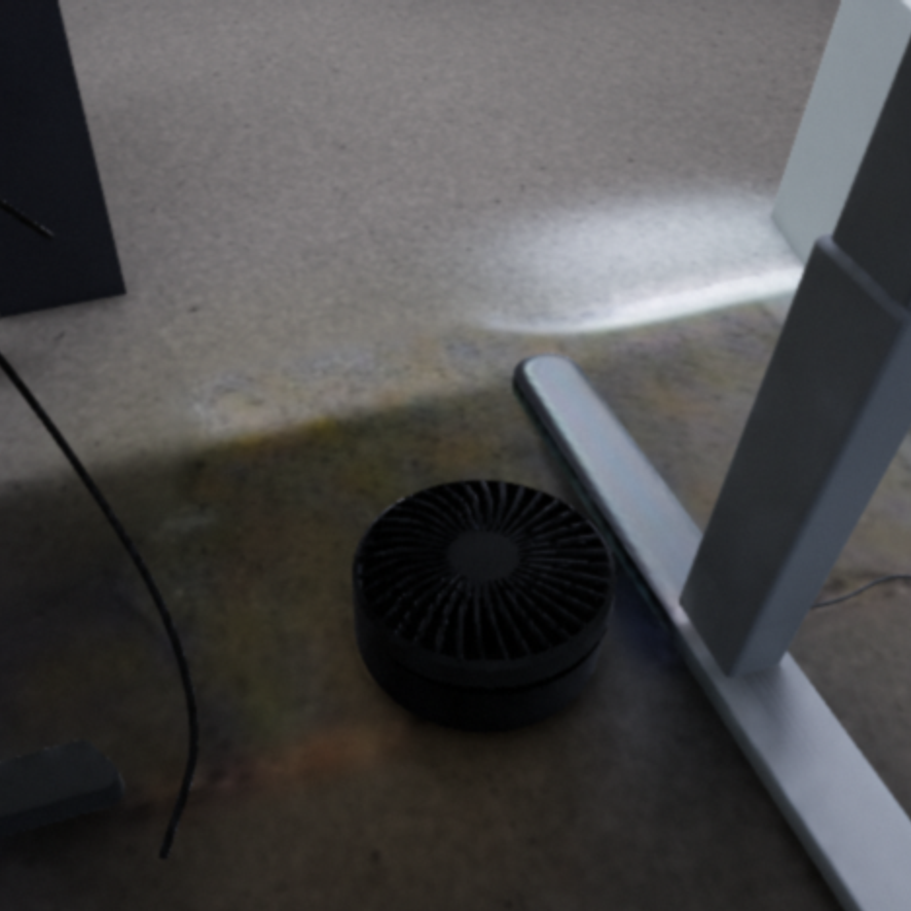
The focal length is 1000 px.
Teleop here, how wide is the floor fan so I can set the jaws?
approx. 19.6 centimetres
